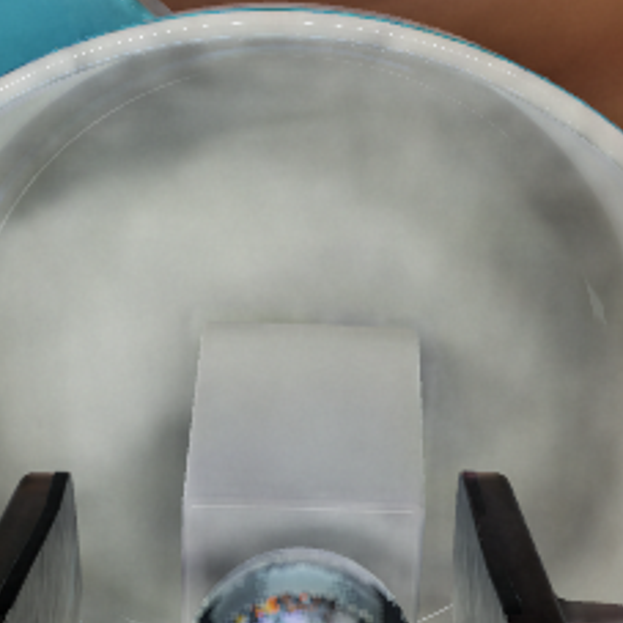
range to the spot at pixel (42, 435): 193mm
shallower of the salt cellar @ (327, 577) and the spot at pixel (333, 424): The salt cellar @ (327, 577)
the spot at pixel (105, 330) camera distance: 187mm
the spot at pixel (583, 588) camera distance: 185mm
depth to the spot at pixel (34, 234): 182mm
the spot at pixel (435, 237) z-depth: 182mm
